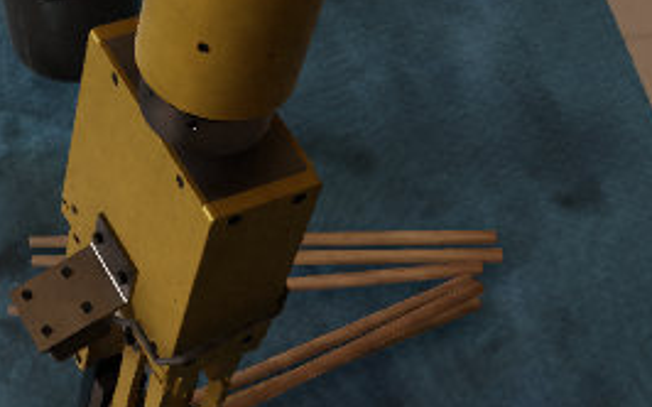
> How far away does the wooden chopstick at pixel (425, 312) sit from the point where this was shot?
Roughly 28.5 inches
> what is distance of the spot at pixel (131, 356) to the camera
Roughly 22.0 inches
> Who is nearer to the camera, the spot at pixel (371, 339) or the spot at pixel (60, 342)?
The spot at pixel (60, 342)
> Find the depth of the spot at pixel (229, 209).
Roughly 18.2 inches
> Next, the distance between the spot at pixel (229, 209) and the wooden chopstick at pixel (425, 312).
Roughly 10.8 inches
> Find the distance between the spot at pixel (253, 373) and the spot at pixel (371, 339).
Roughly 2.3 inches
